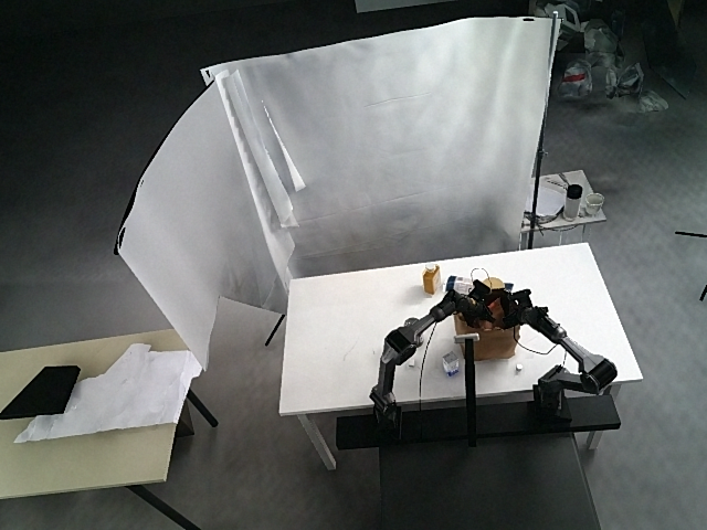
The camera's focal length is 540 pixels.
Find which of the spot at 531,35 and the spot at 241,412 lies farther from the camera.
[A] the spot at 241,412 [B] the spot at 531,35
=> A
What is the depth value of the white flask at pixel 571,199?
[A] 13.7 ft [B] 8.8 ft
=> B
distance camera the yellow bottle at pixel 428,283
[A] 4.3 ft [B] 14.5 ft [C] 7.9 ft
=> C
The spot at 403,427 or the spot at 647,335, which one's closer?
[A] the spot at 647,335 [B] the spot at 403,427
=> B
